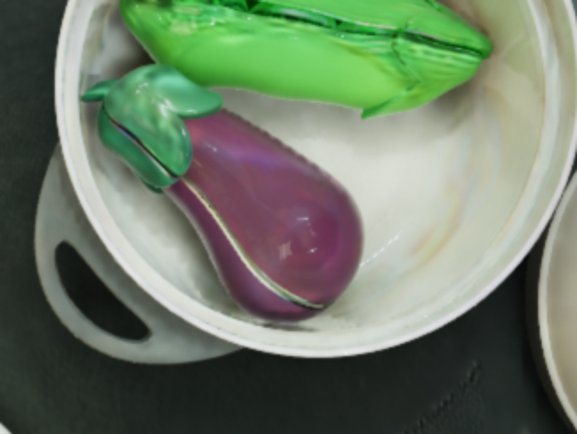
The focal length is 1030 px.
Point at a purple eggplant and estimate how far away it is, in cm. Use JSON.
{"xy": [308, 227], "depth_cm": 24.2}
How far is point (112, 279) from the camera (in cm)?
23.2
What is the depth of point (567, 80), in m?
0.231
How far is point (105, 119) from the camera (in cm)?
25.4
